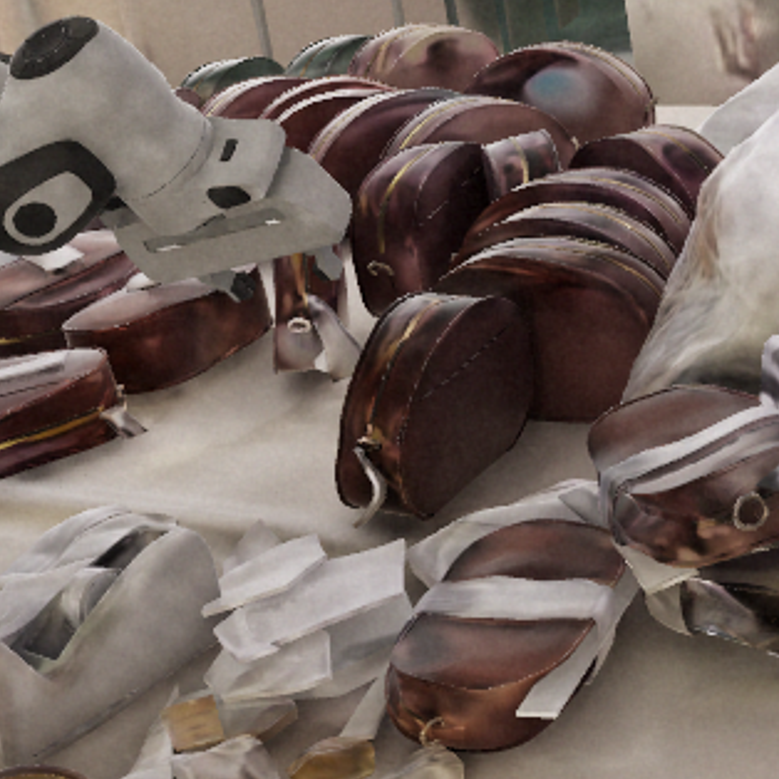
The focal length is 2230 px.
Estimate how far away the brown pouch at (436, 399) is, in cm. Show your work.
Actual size ≈ 19.0 cm
Edge pixels: (426, 520), (446, 295)
Size in pixels = √((446 - 426)² + (520 - 295)²) = 226 px
Distance = focal length · actual size / size in pixels = 2230 · 19.0 / 226 = 187.5 cm
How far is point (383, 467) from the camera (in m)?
1.77
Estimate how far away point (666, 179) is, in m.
2.15
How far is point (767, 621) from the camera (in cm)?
145.0
